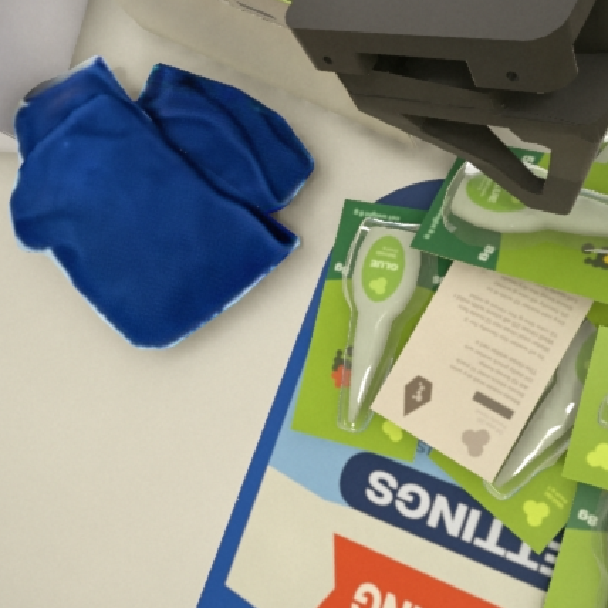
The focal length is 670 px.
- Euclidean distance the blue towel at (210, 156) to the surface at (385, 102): 6.6 inches
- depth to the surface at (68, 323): 14.7 inches
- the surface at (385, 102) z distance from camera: 6.5 inches
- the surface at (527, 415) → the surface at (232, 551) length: 6.1 inches
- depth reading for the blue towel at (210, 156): 12.6 inches
